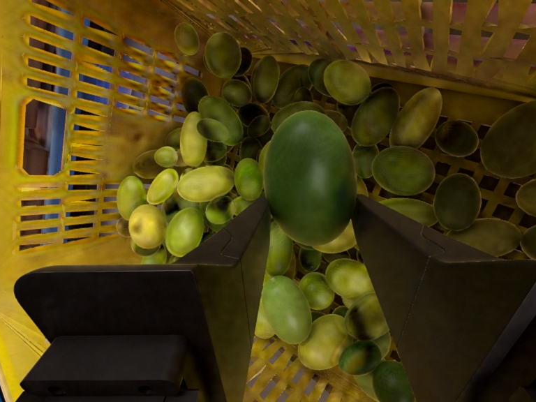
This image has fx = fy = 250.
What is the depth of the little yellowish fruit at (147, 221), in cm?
27.3
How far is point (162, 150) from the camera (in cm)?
30.0
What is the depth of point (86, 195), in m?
0.294
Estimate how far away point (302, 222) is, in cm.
9.4
